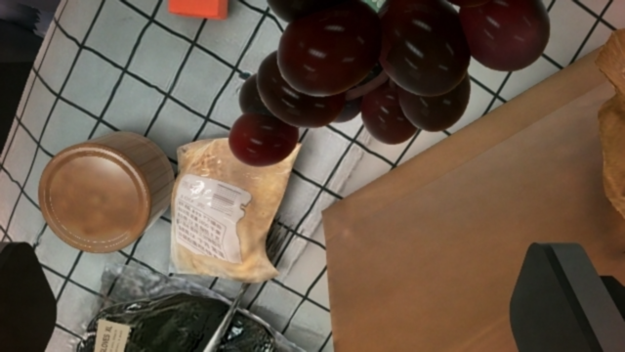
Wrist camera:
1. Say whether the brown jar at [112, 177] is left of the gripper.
yes
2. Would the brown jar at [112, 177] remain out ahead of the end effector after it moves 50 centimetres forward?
no
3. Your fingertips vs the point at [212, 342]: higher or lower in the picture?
higher
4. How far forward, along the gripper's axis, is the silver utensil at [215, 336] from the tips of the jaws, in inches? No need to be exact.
roughly 8 inches
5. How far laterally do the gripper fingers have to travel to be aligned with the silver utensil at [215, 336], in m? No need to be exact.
left 0.08 metres
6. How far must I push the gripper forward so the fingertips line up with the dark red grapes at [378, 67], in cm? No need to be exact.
roughly 5 centimetres
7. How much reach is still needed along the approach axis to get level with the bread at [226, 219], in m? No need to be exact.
roughly 0.23 metres
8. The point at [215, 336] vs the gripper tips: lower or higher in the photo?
lower
